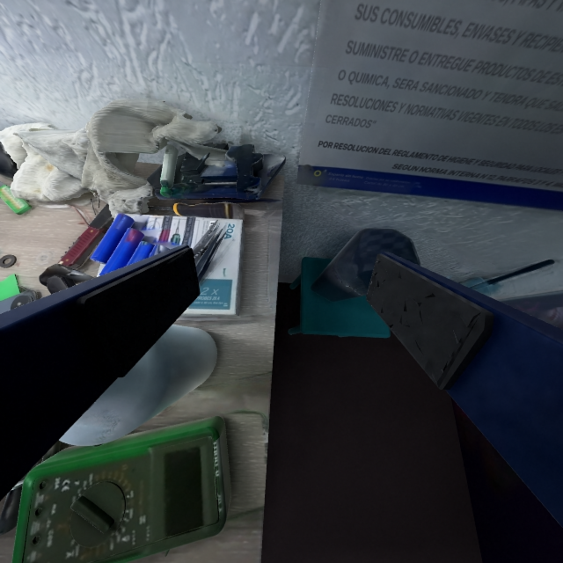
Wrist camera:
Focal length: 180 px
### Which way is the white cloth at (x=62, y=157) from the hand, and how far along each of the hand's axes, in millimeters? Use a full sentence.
Reaching the white cloth means the fingers travel 294 mm to the left, 87 mm up and 191 mm forward.

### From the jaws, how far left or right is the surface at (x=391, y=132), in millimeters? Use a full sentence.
The lateral move that lines the hand up with the surface at (x=391, y=132) is 151 mm to the right.

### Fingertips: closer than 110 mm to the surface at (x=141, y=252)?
no

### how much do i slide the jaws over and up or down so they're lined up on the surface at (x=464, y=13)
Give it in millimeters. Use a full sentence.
Getting the TCP in line with the surface at (x=464, y=13) takes 159 mm to the right and 187 mm up.

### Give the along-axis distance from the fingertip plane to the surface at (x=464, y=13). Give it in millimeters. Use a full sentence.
Along the gripper's pointing direction, the surface at (x=464, y=13) lies ahead of the fingertips by 162 mm.

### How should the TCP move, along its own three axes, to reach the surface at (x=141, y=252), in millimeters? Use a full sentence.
In gripper coordinates, the offset from the fingertips to the surface at (x=141, y=252) is 170 mm to the left, 21 mm down and 121 mm forward.

